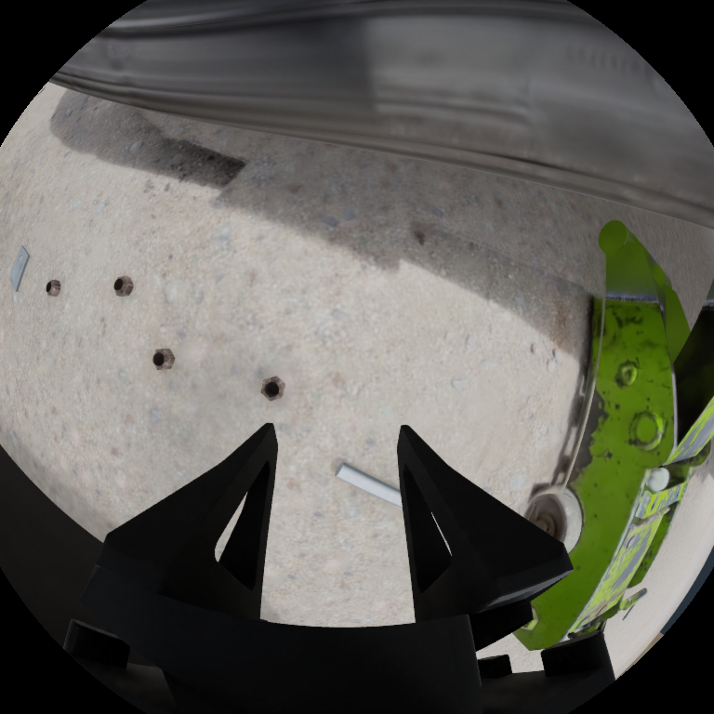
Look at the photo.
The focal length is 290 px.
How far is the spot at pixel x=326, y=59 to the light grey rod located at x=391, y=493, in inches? The distance is about 12.0 in.
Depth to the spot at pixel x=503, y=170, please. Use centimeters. Its depth is about 10.3 cm.
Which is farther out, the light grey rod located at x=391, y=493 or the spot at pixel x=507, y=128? The farther one is the light grey rod located at x=391, y=493.
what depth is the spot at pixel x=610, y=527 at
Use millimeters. The depth is 192 mm.
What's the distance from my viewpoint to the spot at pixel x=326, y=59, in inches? Looks like 2.7 in.
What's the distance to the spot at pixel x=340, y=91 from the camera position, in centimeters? Depth: 8.4 cm.
